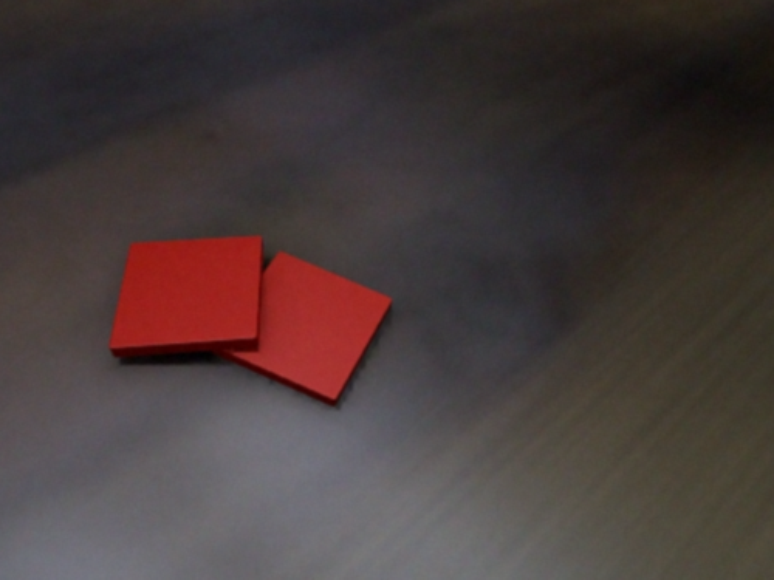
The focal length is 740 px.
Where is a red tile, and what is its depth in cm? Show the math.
Location: (215, 299)
Endpoints: (119, 300), (261, 292)
Size in the image = √((261 - 119)² + (300 - 292)²) = 142 px
Physical size ≈ 2.6 cm
Distance from the camera = focal length · physical size / size in the image = 740 · 2.6 / 142 = 13.5 cm
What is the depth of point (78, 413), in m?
0.127
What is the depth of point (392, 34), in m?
0.210
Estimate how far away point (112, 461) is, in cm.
12.3
